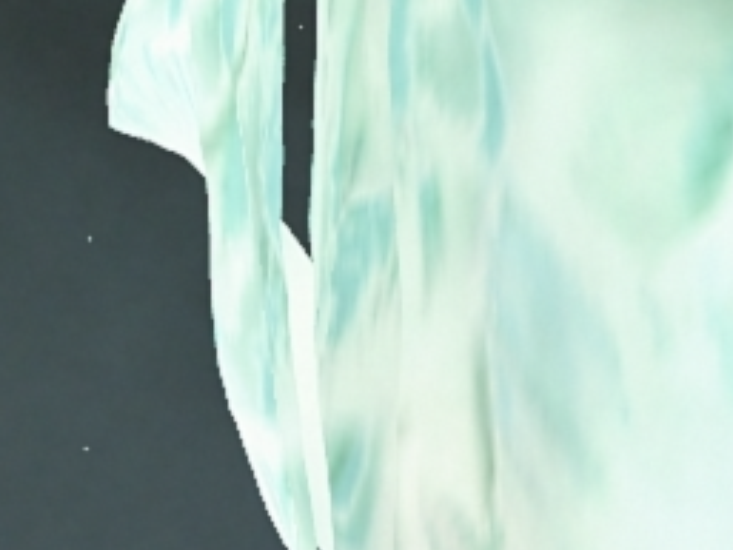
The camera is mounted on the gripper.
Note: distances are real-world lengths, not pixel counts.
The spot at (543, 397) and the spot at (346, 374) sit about 1.8 inches from each other.
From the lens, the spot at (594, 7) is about 6.3 inches away.
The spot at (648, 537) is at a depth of 6.0 inches.
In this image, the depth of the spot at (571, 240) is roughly 6.3 inches.
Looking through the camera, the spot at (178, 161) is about 14.8 inches away.
